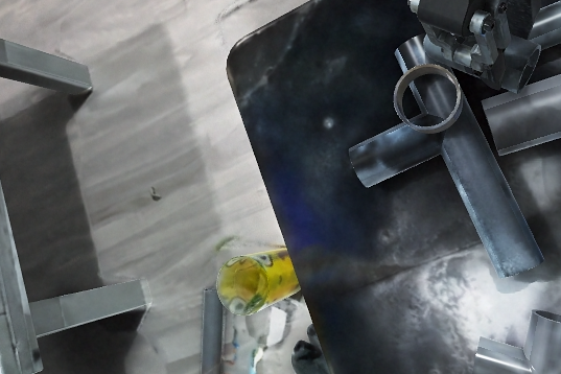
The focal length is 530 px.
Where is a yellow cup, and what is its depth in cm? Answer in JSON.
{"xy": [267, 274], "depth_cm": 58.8}
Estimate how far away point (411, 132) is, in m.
0.37
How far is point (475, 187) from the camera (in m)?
0.35
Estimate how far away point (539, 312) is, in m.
0.35
